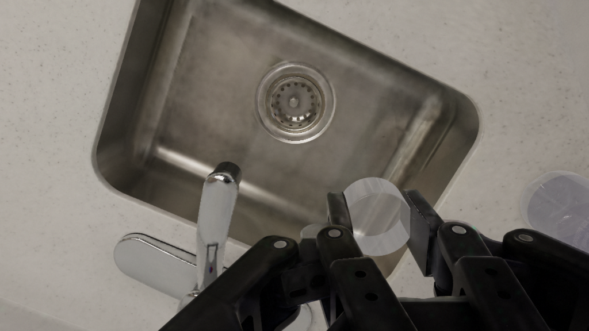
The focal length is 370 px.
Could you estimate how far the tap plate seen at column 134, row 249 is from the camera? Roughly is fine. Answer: 44 centimeters
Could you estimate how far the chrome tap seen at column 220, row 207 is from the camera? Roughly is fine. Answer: 27 centimeters
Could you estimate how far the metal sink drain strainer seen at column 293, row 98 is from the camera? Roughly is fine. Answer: 55 centimeters
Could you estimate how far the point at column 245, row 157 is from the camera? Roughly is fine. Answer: 57 centimeters
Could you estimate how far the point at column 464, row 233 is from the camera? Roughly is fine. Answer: 12 centimeters
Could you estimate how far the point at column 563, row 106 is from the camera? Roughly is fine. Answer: 38 centimeters
